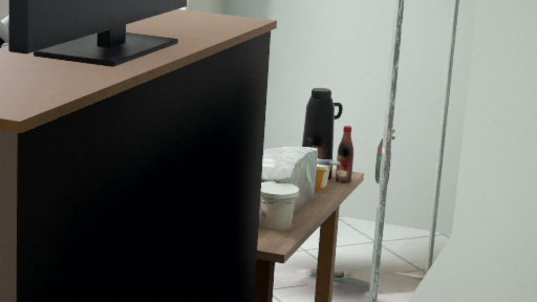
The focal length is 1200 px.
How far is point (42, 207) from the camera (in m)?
2.03
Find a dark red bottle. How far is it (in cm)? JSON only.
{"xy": [346, 178], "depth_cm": 392.5}
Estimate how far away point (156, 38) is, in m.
2.62
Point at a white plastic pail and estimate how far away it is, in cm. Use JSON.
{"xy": [279, 218], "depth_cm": 341.3}
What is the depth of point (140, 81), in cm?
230.8
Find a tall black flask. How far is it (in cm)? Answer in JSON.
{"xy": [314, 123], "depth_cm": 389.0}
